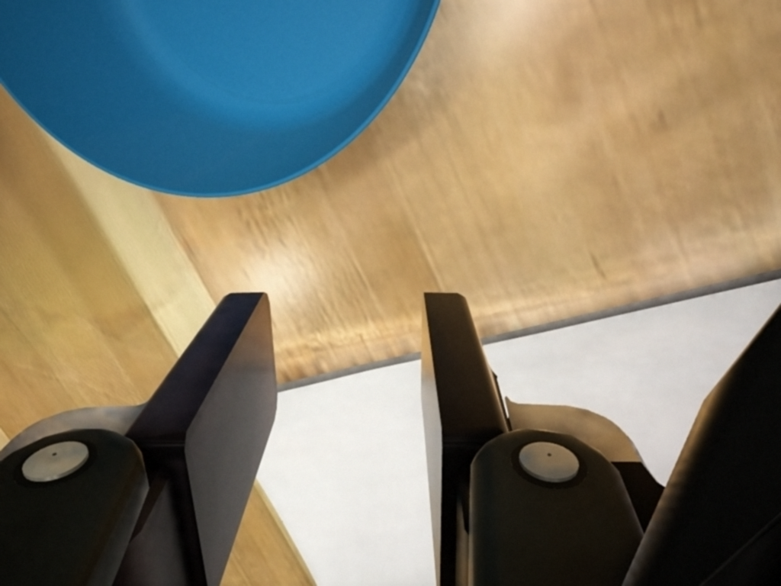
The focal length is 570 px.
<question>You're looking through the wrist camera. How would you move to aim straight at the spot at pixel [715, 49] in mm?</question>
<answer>Move 87 mm to the right and 46 mm up to align with the spot at pixel [715, 49].</answer>
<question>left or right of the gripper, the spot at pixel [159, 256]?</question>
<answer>I'm going with left.</answer>
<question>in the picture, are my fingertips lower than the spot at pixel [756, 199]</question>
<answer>Yes.</answer>
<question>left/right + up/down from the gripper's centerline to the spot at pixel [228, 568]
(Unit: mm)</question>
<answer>Shift 64 mm to the left and 162 mm down.</answer>
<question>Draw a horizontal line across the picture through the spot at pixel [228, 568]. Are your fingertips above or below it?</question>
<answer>In the picture, the fingertips are above the spot at pixel [228, 568].</answer>
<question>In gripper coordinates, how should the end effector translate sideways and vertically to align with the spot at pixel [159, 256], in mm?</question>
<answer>The alignment correction needed for the spot at pixel [159, 256] in the gripper's own frame is 75 mm to the left and 20 mm down.</answer>
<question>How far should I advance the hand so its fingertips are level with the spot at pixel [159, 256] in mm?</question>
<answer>Roughly 112 mm ahead of the tips.</answer>
